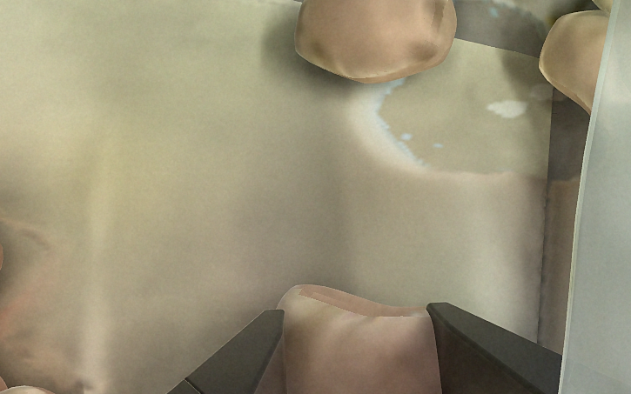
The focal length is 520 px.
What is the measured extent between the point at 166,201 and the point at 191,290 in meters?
0.028

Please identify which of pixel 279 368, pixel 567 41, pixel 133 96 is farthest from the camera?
pixel 133 96

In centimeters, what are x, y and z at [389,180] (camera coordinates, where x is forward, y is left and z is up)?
(16.0, -2.3, 0.5)

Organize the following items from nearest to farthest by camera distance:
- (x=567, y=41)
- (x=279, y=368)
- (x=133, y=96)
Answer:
(x=279, y=368) < (x=567, y=41) < (x=133, y=96)

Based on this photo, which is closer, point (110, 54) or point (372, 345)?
point (372, 345)

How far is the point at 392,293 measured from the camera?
14.5 cm

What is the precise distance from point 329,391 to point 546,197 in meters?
0.097

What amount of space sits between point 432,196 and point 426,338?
0.067m

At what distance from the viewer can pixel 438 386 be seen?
0.096 meters

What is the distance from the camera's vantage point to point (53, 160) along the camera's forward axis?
155 millimetres

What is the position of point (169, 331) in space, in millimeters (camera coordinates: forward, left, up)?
(137, 38, -35)

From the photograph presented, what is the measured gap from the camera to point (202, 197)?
0.153 meters

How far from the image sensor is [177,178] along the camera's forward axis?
0.155m

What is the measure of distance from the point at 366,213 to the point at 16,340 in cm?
10.0

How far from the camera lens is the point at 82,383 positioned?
130 mm

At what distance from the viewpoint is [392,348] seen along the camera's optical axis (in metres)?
0.097

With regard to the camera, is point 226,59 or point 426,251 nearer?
point 426,251

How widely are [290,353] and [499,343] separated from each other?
0.039m

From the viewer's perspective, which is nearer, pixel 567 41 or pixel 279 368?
pixel 279 368

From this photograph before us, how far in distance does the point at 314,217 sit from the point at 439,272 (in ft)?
0.127

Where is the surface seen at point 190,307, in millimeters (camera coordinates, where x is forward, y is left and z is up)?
(140, 34, -30)

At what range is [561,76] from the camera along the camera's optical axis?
0.150m

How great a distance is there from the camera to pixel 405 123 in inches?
6.62
